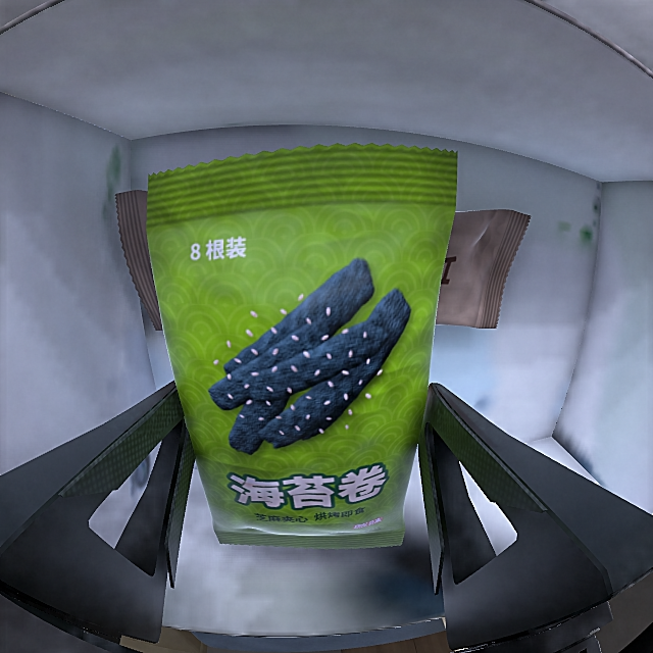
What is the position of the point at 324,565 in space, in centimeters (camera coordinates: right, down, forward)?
(-0.1, 11.0, 12.5)

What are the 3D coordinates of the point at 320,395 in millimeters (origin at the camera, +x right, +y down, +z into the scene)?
(-1, 16, 77)

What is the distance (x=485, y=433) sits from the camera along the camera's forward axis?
0.07 m

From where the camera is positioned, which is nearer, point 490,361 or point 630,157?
point 630,157

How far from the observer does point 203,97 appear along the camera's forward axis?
0.299ft

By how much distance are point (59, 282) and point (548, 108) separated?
0.590 ft

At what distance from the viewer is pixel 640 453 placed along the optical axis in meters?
0.13

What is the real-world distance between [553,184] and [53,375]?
0.26 m

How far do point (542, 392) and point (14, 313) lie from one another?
28.5 centimetres

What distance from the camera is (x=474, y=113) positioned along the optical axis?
0.10 metres

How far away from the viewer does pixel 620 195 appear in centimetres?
13.9

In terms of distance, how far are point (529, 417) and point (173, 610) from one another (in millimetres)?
248

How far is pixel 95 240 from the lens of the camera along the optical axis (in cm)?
11.1

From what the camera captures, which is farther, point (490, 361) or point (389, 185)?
point (490, 361)

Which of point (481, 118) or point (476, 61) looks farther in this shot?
point (481, 118)

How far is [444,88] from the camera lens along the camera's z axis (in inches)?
3.23

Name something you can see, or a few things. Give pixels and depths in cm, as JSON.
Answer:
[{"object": "green seaweed snack pack", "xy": [339, 342], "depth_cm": 7.3}]

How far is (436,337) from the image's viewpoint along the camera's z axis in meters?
0.18
